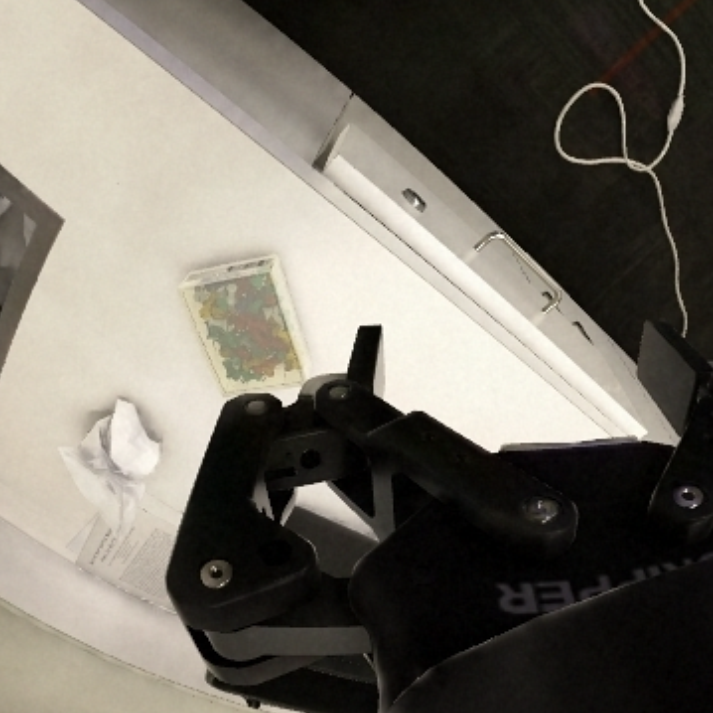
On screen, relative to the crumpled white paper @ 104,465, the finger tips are higher.
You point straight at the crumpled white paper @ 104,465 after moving 11.4 inches to the left and 7.2 inches down.
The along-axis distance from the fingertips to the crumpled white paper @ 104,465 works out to 5.0 inches.
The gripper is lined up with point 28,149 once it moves 11.8 inches to the left and 2.7 inches up.
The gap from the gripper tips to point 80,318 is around 13.3 inches.
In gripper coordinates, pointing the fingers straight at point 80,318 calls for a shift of 11.5 inches to the left and 2.6 inches down.
